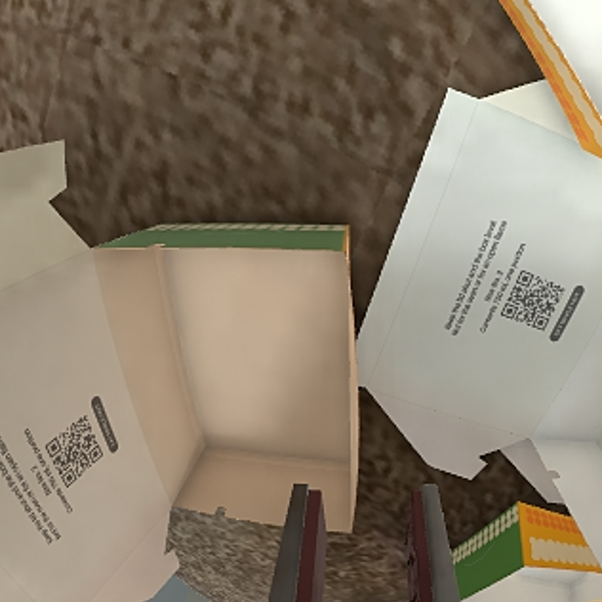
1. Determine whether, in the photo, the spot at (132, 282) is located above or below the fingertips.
above
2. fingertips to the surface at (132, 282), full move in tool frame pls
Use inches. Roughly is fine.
left by 5, then up by 0, then forward by 5
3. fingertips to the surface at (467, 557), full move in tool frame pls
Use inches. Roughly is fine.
right by 3, then down by 9, then forward by 4
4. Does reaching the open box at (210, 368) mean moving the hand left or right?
left
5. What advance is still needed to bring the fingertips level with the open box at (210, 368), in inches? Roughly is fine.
6
